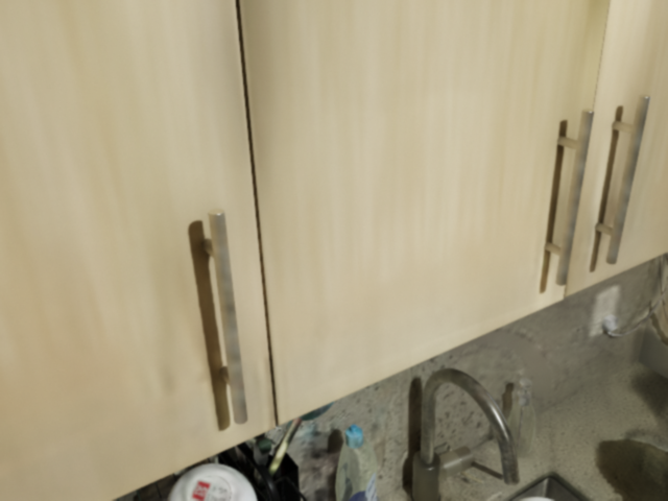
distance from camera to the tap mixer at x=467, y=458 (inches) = 49.2
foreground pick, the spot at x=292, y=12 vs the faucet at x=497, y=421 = spot at x=292, y=12
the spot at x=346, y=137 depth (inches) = 21.3
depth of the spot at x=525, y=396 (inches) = 51.2
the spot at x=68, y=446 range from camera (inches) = 20.1
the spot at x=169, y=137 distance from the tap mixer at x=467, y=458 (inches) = 39.2
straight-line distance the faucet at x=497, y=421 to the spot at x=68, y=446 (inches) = 26.3
